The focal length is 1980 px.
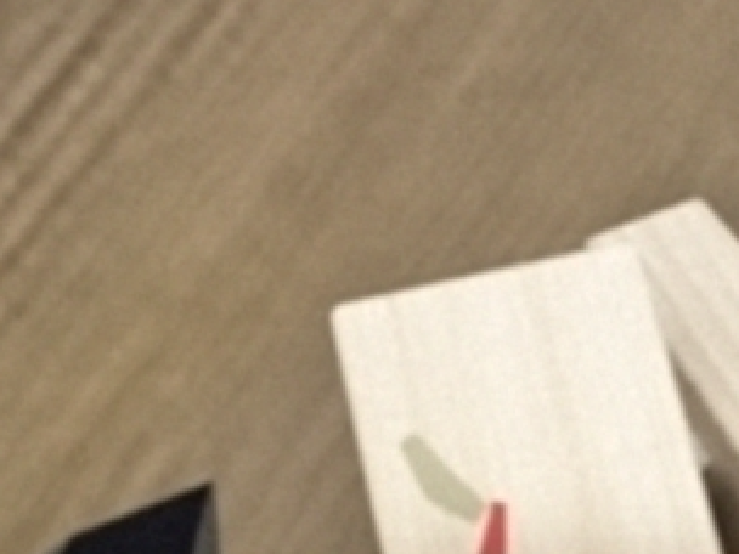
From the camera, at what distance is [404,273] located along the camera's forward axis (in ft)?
0.76

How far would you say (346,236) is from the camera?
0.23 metres

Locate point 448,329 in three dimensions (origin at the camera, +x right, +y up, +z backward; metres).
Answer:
(0.007, -0.005, -0.171)

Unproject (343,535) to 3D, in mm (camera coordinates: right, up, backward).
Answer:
(-3, -29, -223)

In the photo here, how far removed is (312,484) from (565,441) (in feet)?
0.21

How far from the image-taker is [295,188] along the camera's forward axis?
23.5cm

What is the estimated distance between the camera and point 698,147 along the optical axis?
0.23m

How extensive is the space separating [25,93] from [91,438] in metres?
0.04

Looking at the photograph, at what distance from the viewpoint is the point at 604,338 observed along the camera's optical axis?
0.17 meters

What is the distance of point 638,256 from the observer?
0.564 ft

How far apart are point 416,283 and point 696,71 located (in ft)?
0.14

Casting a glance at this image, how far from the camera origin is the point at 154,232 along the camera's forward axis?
0.23 meters

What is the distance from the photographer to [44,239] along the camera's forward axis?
235 millimetres

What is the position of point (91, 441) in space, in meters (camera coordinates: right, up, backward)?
(-0.031, -0.019, -0.228)

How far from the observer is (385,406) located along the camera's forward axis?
0.17 m
